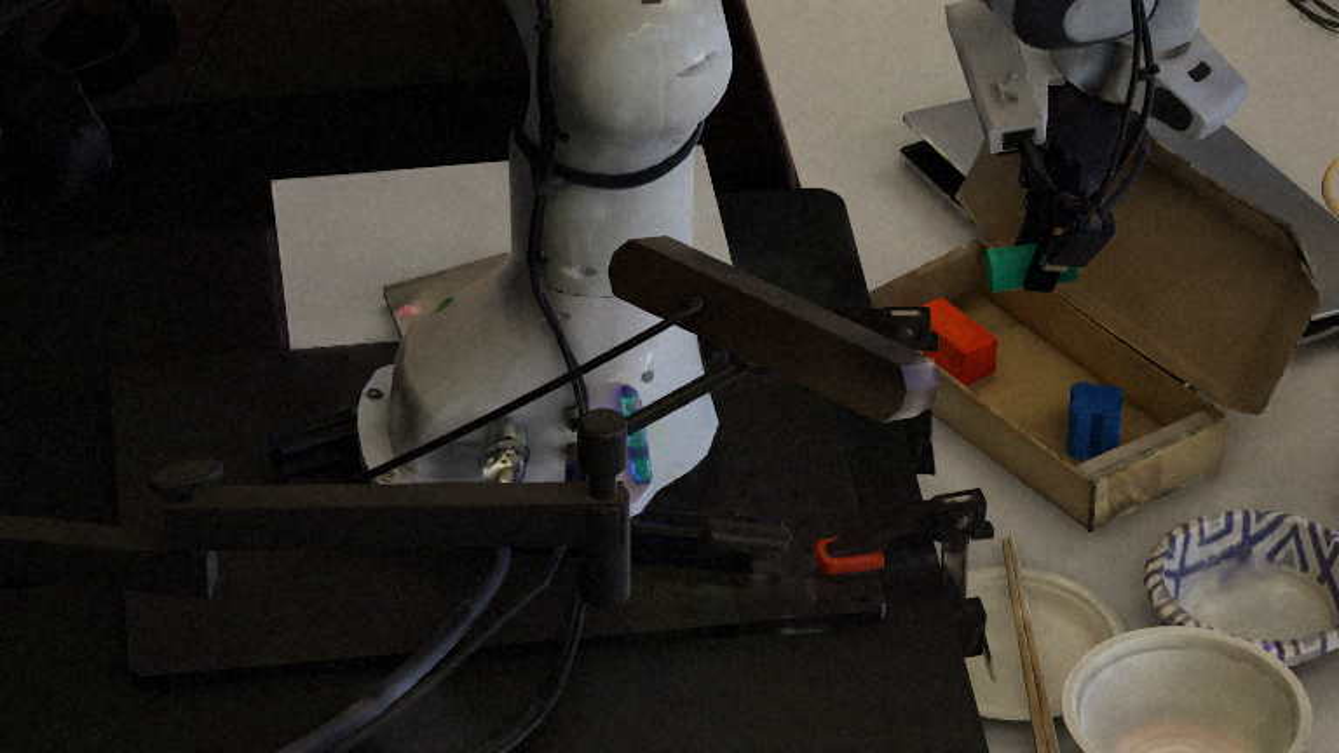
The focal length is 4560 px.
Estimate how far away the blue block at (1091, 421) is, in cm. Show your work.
Physical size ≈ 3.6 cm
Edge pixels: (1067, 419), (1120, 424)
Size in pixels = √((1120 − 1067)² + (424 − 419)²) = 53 px
Depth = focal length × physical size / size in pixels = 4560 × 3.6 / 53 = 309.7 cm
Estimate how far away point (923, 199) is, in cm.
337.1
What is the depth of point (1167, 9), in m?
2.923
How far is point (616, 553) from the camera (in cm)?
219.5
